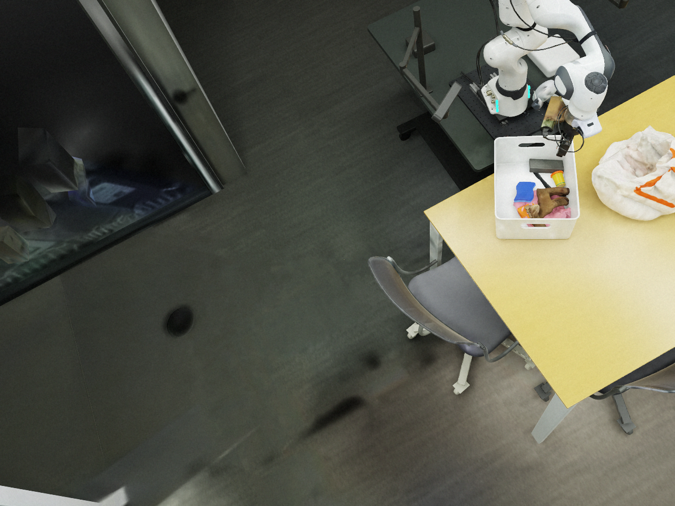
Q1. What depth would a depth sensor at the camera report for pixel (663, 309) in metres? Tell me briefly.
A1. Estimated at 1.91 m.

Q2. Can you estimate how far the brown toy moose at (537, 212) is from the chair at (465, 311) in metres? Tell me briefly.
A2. About 0.49 m apart.

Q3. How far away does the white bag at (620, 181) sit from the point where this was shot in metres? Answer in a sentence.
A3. I'd say 2.01 m.

